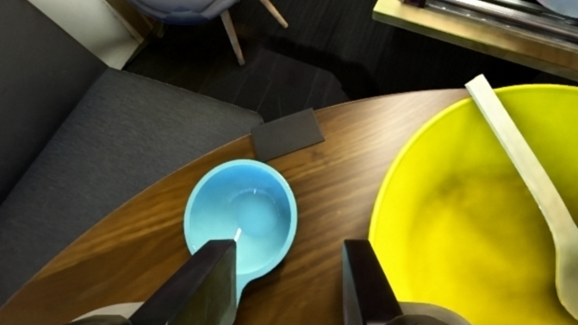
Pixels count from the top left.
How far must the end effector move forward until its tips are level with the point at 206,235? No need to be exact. 9 centimeters
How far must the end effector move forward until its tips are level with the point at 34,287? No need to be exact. 11 centimeters
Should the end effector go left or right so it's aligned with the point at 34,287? left
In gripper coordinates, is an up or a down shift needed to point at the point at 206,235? down
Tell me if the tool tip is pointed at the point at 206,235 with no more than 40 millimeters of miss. no
